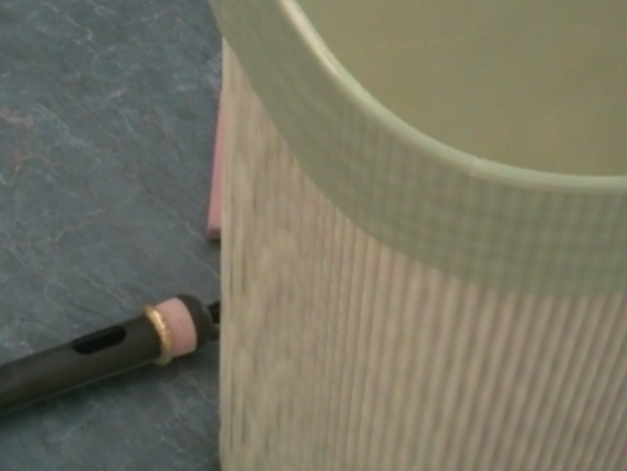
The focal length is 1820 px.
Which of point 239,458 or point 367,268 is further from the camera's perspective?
point 239,458

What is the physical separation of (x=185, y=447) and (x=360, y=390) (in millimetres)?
229

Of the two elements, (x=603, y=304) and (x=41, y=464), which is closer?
(x=603, y=304)

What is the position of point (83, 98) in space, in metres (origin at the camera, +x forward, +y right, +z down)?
(1.034, -0.131, -0.078)

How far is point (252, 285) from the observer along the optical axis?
0.703 m

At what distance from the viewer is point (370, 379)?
619 millimetres

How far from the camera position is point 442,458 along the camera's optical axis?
0.628 metres

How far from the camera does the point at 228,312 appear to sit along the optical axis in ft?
2.460

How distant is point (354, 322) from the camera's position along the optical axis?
61.2cm

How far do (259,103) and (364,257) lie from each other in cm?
8.3

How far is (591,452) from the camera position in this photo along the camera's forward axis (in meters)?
0.633

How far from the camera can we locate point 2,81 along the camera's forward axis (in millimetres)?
1038

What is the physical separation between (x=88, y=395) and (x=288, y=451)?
180mm

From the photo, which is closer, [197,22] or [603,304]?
[603,304]

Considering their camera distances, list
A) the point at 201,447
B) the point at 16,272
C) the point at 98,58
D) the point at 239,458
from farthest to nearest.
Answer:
the point at 98,58
the point at 16,272
the point at 201,447
the point at 239,458

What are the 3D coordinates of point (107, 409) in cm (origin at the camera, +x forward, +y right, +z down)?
(85.3, -9.6, 8.2)

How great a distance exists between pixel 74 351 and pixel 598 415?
0.307m

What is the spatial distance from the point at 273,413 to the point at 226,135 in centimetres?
11.1

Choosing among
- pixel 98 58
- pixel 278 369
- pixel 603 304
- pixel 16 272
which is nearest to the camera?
pixel 603 304

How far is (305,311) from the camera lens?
64.4cm

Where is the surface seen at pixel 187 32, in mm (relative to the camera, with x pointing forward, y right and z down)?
(1095, -76, -122)

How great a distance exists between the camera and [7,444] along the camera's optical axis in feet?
2.723
